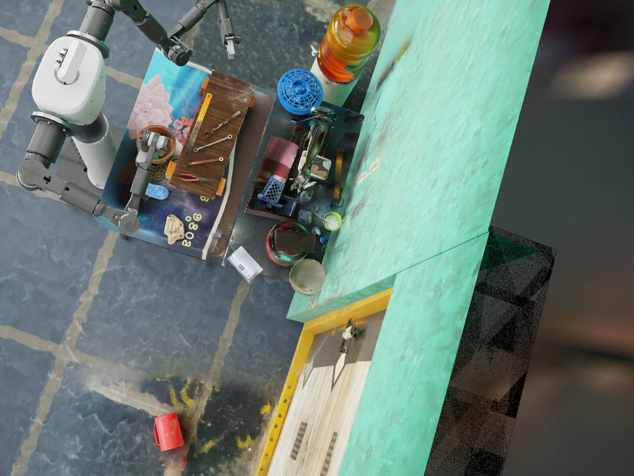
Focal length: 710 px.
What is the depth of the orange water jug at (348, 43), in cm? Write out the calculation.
Physical size ≈ 25.9 cm
Endpoints: (327, 27), (368, 58)
Apparent size = √((368 - 327)² + (58 - 27)²) = 51 px
Distance from the camera = focal length × physical size / apparent size = 710 × 25.9 / 51 = 360.6 cm
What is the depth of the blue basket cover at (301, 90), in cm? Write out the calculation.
Physical size ≈ 22.0 cm
Endpoints: (277, 90), (322, 90)
Apparent size = 322 - 277 = 45 px
Distance from the camera = focal length × physical size / apparent size = 710 × 22.0 / 45 = 347.1 cm
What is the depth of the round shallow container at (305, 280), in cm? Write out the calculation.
Physical size ≈ 17.4 cm
Endpoints: (301, 294), (312, 259)
Apparent size = √((312 - 301)² + (294 - 259)²) = 37 px
Distance from the camera = focal length × physical size / apparent size = 710 × 17.4 / 37 = 333.9 cm
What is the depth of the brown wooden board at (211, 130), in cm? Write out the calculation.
Physical size ≈ 59.1 cm
Endpoints: (190, 192), (231, 76)
Apparent size = √((231 - 190)² + (192 - 76)²) = 123 px
Distance from the camera = focal length × physical size / apparent size = 710 × 59.1 / 123 = 341.1 cm
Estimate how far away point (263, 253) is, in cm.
339.5
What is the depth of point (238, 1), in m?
4.442
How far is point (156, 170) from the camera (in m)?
3.367
